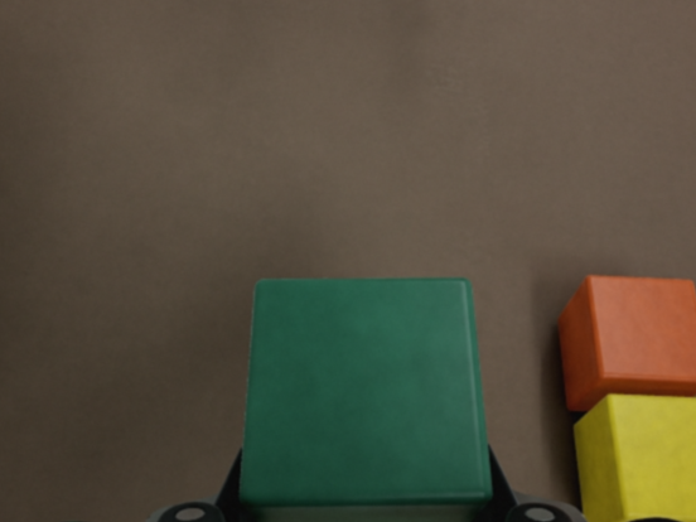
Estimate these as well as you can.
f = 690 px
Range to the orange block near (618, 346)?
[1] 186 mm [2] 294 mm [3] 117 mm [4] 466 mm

[2]

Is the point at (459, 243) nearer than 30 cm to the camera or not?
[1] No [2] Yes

[1]

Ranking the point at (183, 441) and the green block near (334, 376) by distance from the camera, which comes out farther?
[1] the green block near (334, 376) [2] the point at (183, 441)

[2]

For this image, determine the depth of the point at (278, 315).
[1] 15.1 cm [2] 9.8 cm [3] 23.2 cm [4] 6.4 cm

[1]

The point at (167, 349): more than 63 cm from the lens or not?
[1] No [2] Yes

[1]

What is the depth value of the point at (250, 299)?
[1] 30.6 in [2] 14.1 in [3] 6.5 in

[2]

